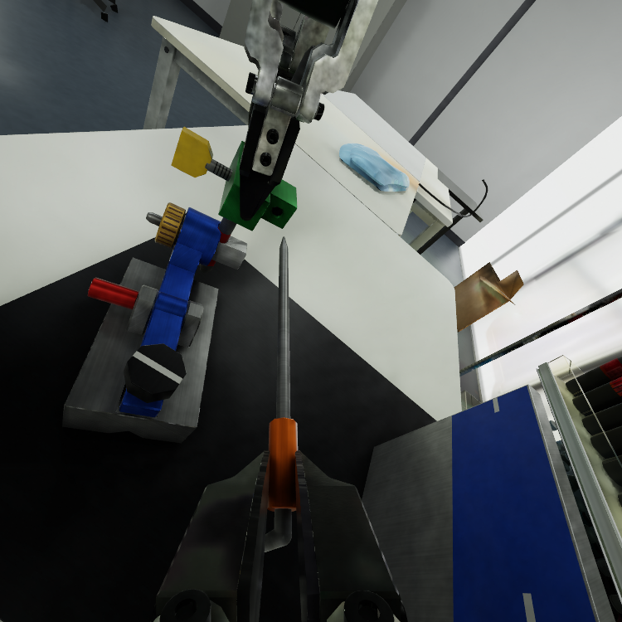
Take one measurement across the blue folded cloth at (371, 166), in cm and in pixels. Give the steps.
Actual size ≈ 25.4 cm
Opposite edges: (343, 144), (403, 190)
Size in pixels = √((403 − 343)² + (190 − 144)²) = 76 px
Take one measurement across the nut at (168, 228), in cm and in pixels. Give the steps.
Actual size ≈ 2.8 cm
Opposite edges: (162, 245), (177, 205)
Size in pixels = √((177 − 162)² + (245 − 205)²) = 43 px
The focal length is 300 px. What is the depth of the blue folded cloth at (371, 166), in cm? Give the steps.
Distance = focal length × actual size ÷ size in pixels = 300 × 25.4 ÷ 76 = 100.3 cm
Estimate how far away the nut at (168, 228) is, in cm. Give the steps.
Distance = focal length × actual size ÷ size in pixels = 300 × 2.8 ÷ 43 = 19.5 cm
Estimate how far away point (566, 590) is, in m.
0.11
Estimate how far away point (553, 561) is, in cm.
11.5
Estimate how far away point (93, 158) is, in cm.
32.6
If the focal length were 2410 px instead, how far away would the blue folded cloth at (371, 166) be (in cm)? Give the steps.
Distance = focal length × actual size ÷ size in pixels = 2410 × 25.4 ÷ 76 = 805.4 cm
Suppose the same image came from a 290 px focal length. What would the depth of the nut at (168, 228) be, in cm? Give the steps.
Distance = focal length × actual size ÷ size in pixels = 290 × 2.8 ÷ 43 = 18.9 cm
